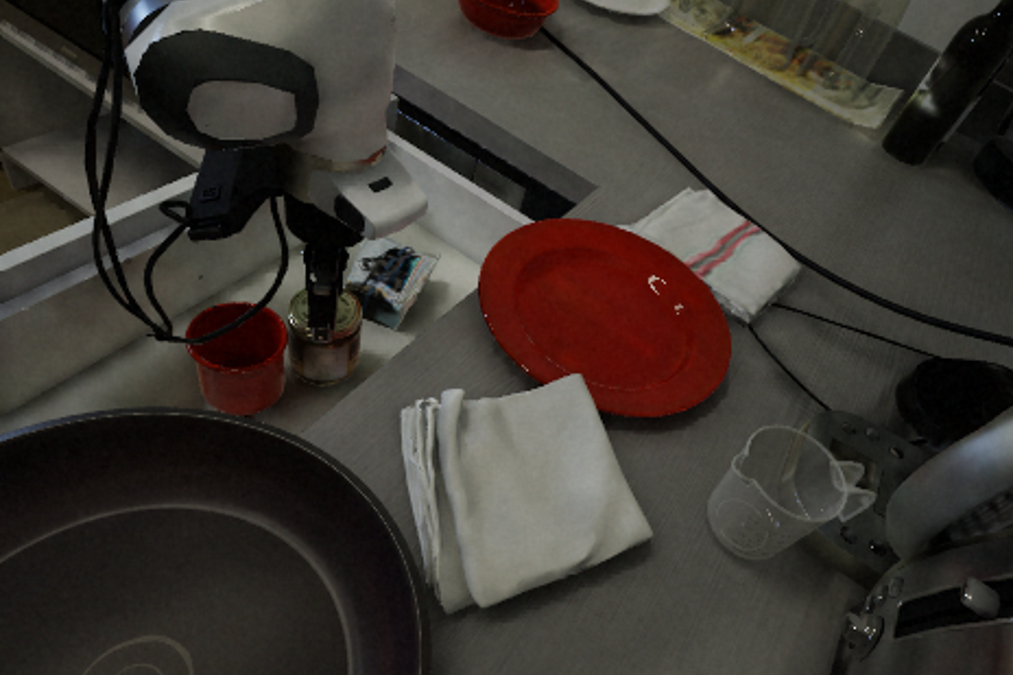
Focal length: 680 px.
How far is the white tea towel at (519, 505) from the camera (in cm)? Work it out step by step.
Real size ~ 13.8 cm
Edge pixels: (479, 399), (548, 583)
Size in pixels = sqrt((548 - 479)**2 + (583 - 399)**2) = 197 px
Distance = focal length * real size / size in pixels = 680 * 13.8 / 197 = 47.6 cm
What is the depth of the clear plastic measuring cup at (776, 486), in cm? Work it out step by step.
Real size ~ 10.8 cm
Edge pixels: (708, 519), (835, 459)
Size in pixels = sqrt((835 - 708)**2 + (519 - 459)**2) = 140 px
Distance = focal length * real size / size in pixels = 680 * 10.8 / 140 = 52.5 cm
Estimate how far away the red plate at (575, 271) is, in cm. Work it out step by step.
Real size ~ 25.4 cm
Edge pixels: (484, 261), (726, 372)
Size in pixels = sqrt((726 - 484)**2 + (372 - 261)**2) = 266 px
Distance = focal length * real size / size in pixels = 680 * 25.4 / 266 = 64.9 cm
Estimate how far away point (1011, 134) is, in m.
1.251
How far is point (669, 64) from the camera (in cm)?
111.8
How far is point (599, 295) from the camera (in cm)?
69.7
